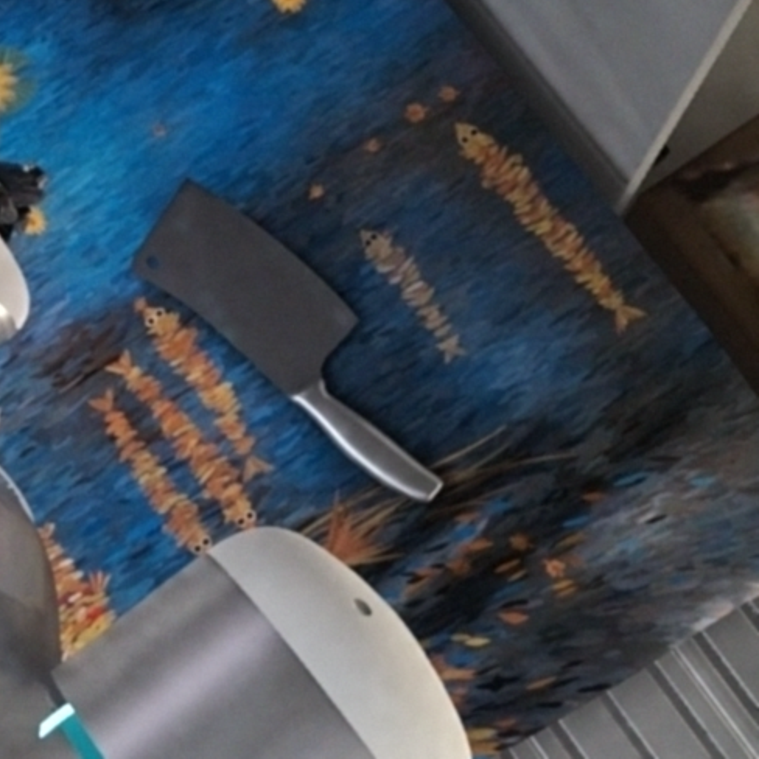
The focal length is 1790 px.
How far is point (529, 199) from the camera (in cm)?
133.5
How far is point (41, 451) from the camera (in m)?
1.31
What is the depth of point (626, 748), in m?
1.24
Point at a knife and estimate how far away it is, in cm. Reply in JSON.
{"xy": [268, 282], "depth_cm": 132.7}
